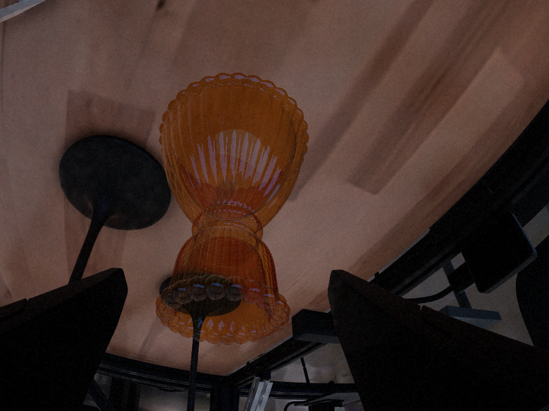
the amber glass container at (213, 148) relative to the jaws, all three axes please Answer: The move is 0.2 in left, 1.4 in up and 1.0 in forward.
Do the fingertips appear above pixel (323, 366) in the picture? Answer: Yes.
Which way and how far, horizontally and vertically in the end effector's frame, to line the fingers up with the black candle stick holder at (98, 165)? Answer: The alignment correction needed for the black candle stick holder at (98, 165) in the tool frame is 2.7 in left and 0.7 in up.
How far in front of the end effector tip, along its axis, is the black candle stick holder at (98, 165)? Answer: It's 2.5 in.
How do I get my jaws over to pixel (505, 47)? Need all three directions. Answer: Move the gripper 5.3 in right, 3.5 in up and 1.8 in forward.
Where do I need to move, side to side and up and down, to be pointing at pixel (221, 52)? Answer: Roughly 0.1 in left and 2.7 in up.
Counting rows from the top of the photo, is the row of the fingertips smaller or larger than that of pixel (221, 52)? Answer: The row number is larger for the fingertips.
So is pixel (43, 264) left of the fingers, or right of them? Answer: Going by the photo, left.
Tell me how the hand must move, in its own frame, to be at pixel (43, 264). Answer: The TCP reaches pixel (43, 264) after a tool-frame translation of 6.8 in left, 3.2 in down and 4.4 in forward.
